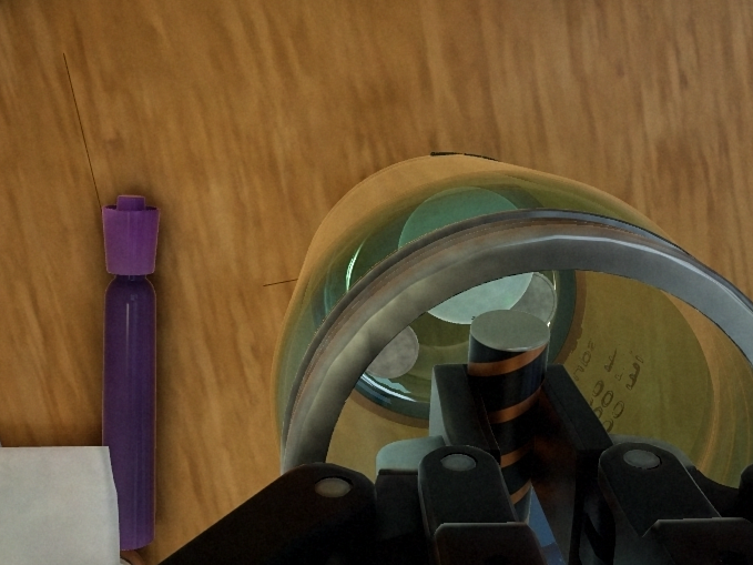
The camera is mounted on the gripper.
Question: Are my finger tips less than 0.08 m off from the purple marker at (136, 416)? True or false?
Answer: false

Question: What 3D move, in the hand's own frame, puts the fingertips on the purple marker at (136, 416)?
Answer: left: 0.100 m / down: 0.053 m / forward: 0.112 m

